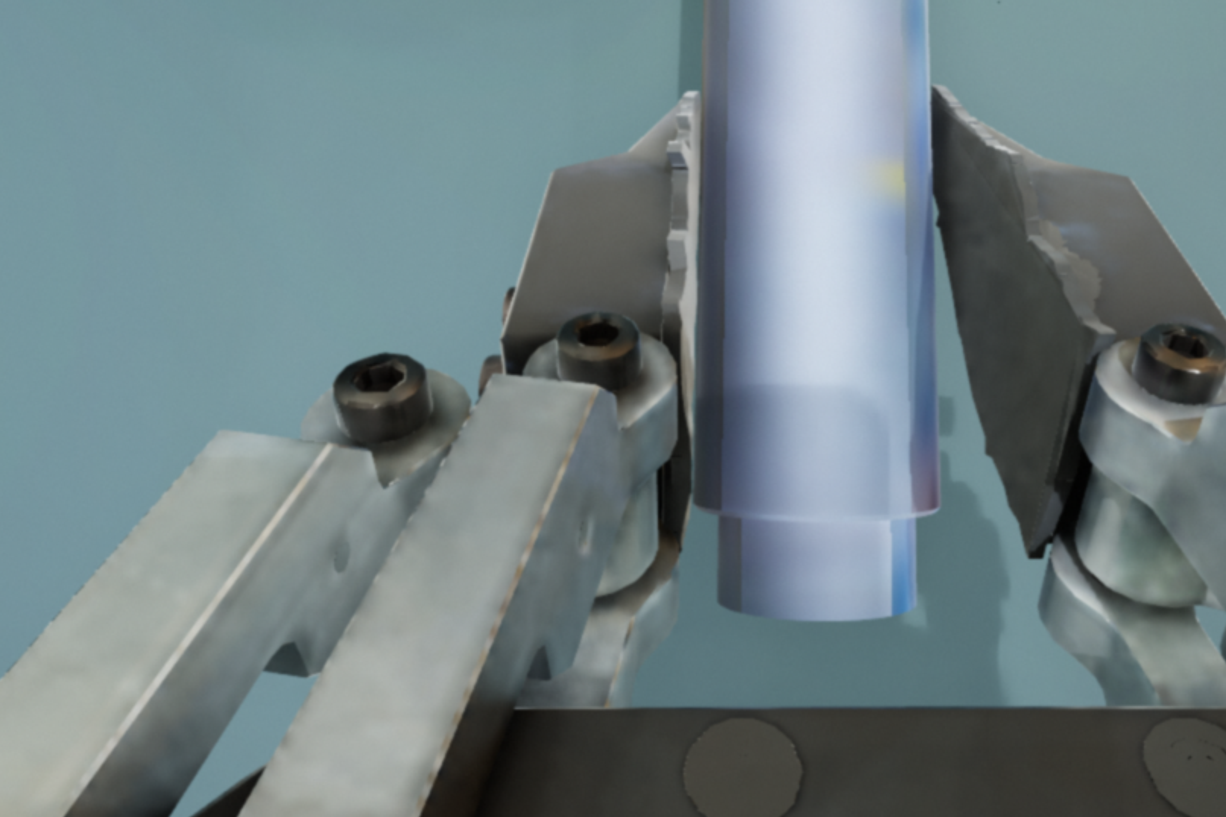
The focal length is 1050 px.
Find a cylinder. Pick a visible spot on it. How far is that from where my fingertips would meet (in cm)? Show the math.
Where the fingertips would meet: at (810, 107), depth ≈ 12.9 cm
Cylinder: at (851, 228), depth ≈ 10.8 cm
Ahead = object depth − fingertip depth = 10.8 − 12.9 = -2.1 cm
Right of the fingertips ≈ 0.3 cm
Down from the fingertips ≈ 1.6 cm
Total distance = √(ahead² + right² + down²) = √((-2.1)² + 0.3² + 1.6²) = 2.7 cm
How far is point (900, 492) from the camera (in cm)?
10.7
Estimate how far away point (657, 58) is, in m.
0.156
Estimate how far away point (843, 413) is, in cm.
10.5
